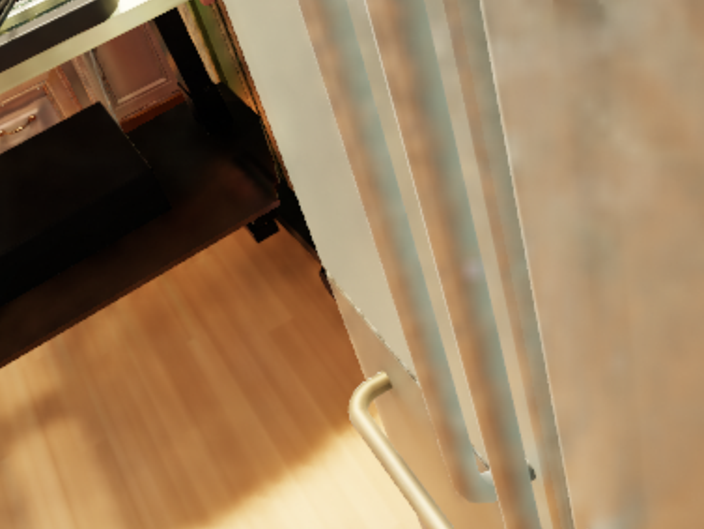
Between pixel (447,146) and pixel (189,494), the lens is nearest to pixel (447,146).
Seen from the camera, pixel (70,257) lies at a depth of 1.7 metres.
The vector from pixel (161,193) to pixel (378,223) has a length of 1.2 metres.
